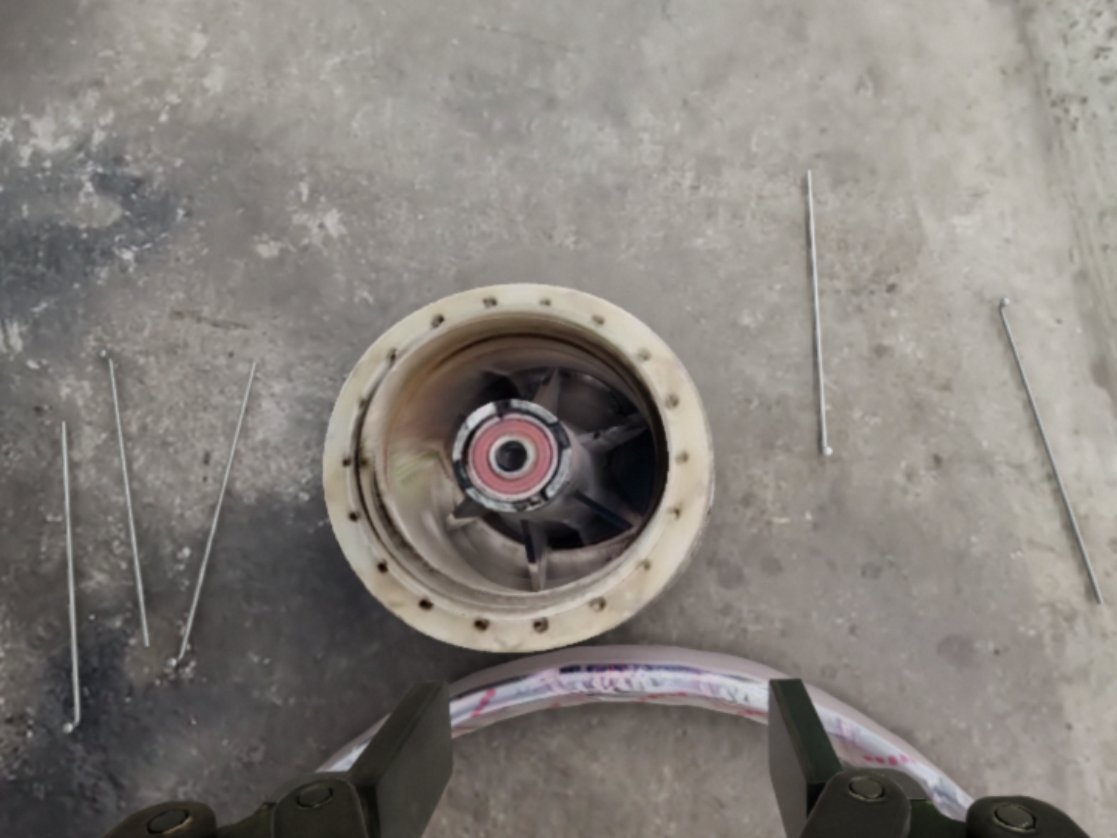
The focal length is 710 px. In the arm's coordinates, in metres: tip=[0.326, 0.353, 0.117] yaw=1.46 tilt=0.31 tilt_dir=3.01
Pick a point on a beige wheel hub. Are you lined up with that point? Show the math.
Beige wheel hub: at (501, 520)
Going straight down, the gripper lands at: (636, 634)
Offset right in the image ≈ -0.066 m
Offset up in the image ≈ 0.058 m
Image right, in the arm's axes = (cos(yaw), sin(yaw)) = (cos(1.46), sin(1.46)) = (0.111, 0.994)
Image up, in the arm's axes = (-sin(yaw), cos(yaw)) = (-0.994, 0.111)
Move = offset right · image right + offset up · image up = -0.066 · (0.111, 0.994) + 0.058 · (-0.994, 0.111) = (-0.065, -0.059) m
New position = tip + move = (0.326, 0.353) + (-0.065, -0.059) = (0.261, 0.294) m
Distance to move = √((-0.065)² + (-0.059)²) = 0.088 m
Lined up (within 0.02 m)? 0.088 ≥ 0.02, so no
